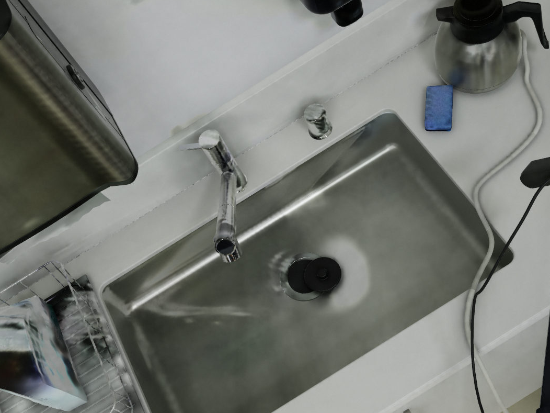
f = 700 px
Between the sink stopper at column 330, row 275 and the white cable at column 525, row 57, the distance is 59 cm.
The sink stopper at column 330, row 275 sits 147 cm from the camera.
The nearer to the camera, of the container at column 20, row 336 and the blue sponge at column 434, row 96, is the container.
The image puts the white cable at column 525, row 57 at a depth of 141 cm.
